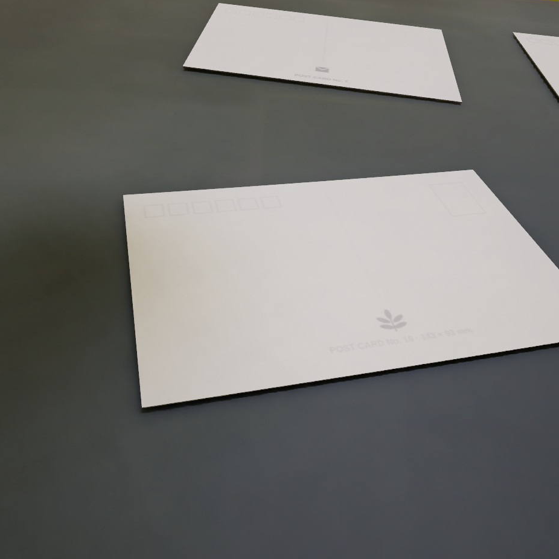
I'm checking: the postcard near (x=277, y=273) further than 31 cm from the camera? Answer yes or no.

no

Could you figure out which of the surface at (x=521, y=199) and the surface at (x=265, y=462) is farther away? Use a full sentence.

Ranking the surface at (x=521, y=199) and the surface at (x=265, y=462) by depth, the farther comes out as the surface at (x=521, y=199).

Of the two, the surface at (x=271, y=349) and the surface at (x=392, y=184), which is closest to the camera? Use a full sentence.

Of the surface at (x=271, y=349) and the surface at (x=392, y=184), the lower depth value goes to the surface at (x=271, y=349).

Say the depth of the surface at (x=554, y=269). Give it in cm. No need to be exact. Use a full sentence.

Along the camera's viewing axis, the surface at (x=554, y=269) is 20 cm out.

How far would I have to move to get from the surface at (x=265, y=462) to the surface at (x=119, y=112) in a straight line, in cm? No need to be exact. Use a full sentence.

Taking depth into account, the surface at (x=265, y=462) and the surface at (x=119, y=112) are 18 cm apart.

